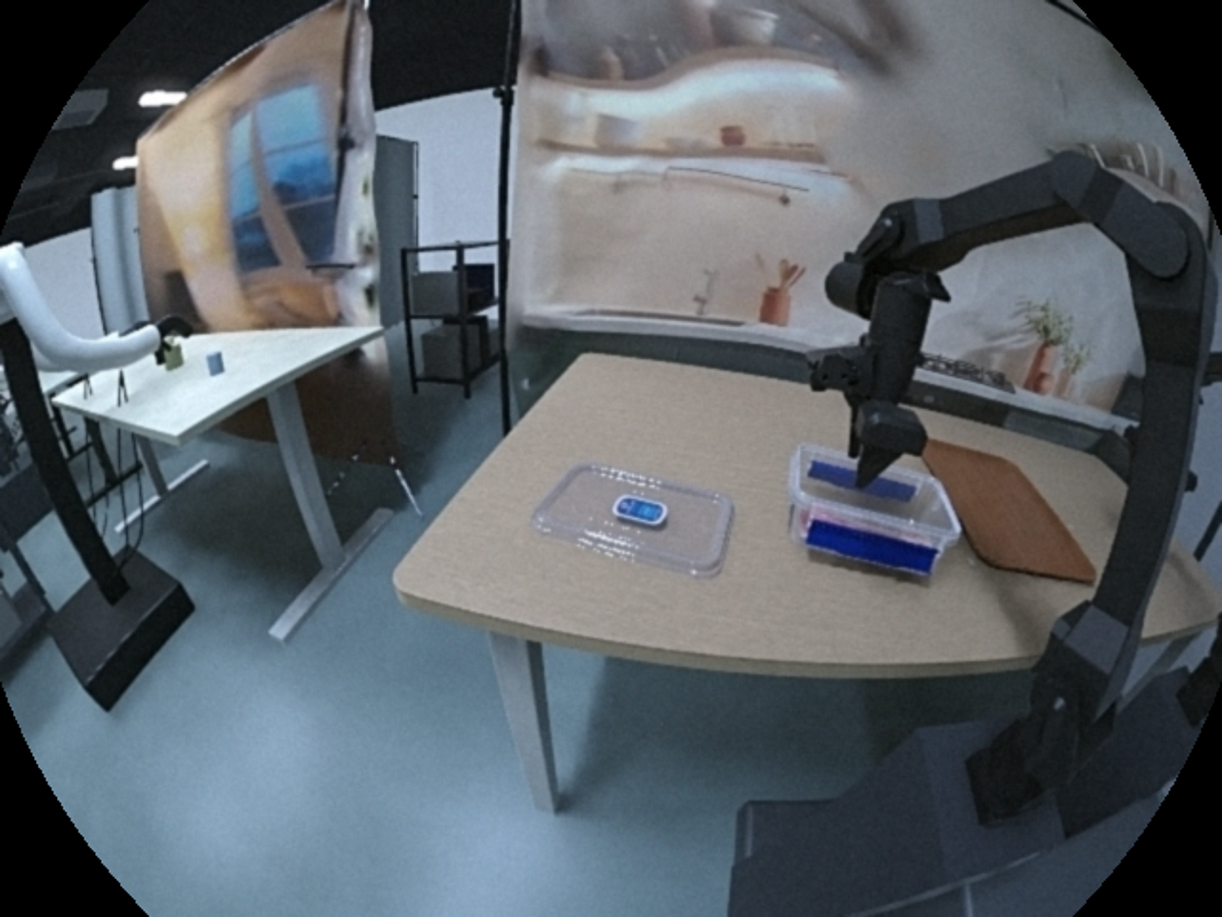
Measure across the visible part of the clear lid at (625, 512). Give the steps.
True span ≈ 20.5 cm
Edge pixels: (549, 491), (729, 542)
Span in the image = √((729 - 549)² + (542 - 491)²) = 187 px
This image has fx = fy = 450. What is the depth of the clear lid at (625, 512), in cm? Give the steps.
Depth = focal length × true span / span in the image = 450 × 20.5 / 187 = 49.3 cm
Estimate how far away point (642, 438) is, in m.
0.672
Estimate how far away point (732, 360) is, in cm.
106.2
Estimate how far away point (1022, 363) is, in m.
0.754
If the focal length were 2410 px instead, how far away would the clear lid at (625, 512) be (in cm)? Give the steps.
Depth = focal length × true span / span in the image = 2410 × 20.5 / 187 = 264.2 cm
